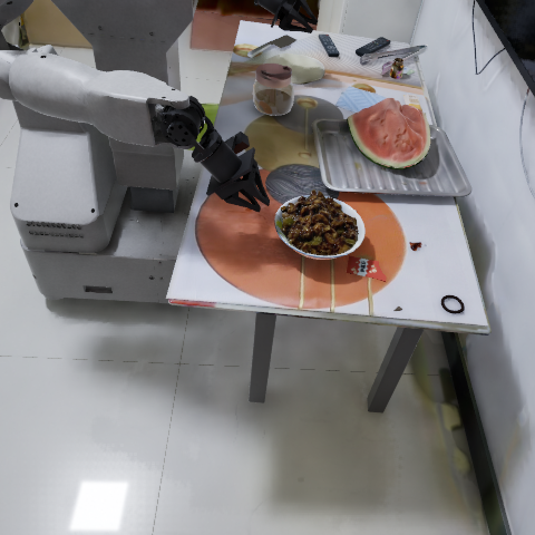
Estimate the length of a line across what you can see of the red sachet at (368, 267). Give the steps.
Real size ≈ 7.0 cm
Opposite edges: (347, 263), (382, 271)
Apparent size = √((382 - 347)² + (271 - 263)²) = 36 px
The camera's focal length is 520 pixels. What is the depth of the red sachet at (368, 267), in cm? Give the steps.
Depth = focal length · real size / apparent size = 520 · 7.0 / 36 = 101.1 cm
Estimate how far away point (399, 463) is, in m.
1.344
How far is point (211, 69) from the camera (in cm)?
260.2
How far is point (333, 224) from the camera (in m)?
1.025
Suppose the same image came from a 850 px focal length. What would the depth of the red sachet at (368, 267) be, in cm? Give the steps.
Depth = focal length · real size / apparent size = 850 · 7.0 / 36 = 165.3 cm
